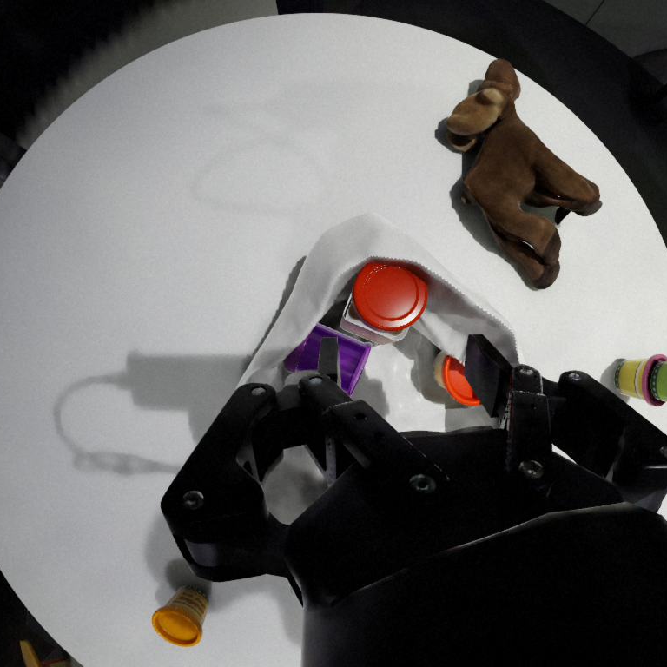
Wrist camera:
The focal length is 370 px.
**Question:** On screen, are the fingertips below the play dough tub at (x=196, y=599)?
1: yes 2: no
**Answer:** 2: no

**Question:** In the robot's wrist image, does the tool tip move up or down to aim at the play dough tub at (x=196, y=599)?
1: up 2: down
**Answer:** 2: down

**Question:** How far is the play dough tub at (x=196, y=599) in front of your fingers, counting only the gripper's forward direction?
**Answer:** 0.3 inches

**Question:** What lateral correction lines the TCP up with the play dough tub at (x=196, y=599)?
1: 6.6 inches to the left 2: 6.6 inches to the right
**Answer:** 1: 6.6 inches to the left

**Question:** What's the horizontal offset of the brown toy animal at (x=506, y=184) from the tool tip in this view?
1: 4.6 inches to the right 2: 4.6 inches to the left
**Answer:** 1: 4.6 inches to the right

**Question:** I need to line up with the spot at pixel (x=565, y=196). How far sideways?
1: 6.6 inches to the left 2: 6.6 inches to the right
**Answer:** 2: 6.6 inches to the right

